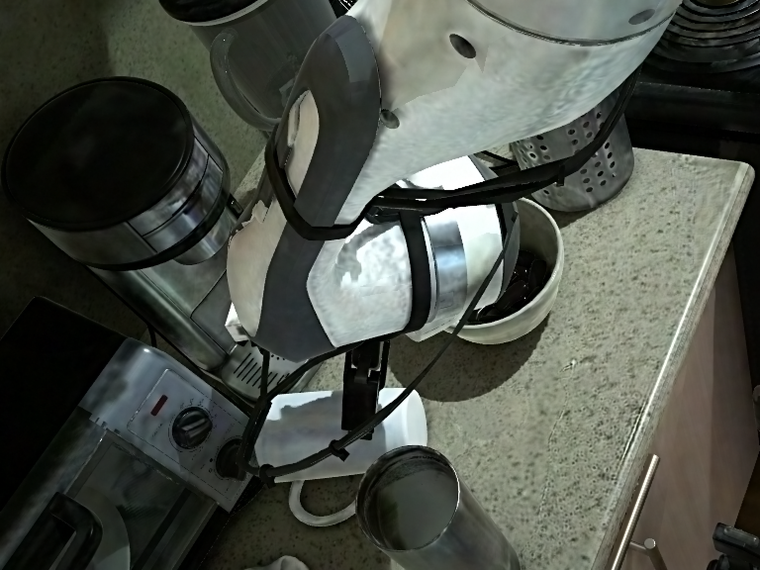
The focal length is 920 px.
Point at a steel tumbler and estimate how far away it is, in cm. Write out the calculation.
Position in the image: (409, 518)
Edges: (390, 557), (474, 495)
Span in the image = √((474 - 390)² + (557 - 495)²) = 104 px
True span ≈ 7.8 cm
Depth = focal length · true span / span in the image = 920 · 7.8 / 104 = 69.0 cm
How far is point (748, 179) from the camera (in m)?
0.921
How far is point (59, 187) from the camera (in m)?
0.784
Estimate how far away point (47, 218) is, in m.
0.774
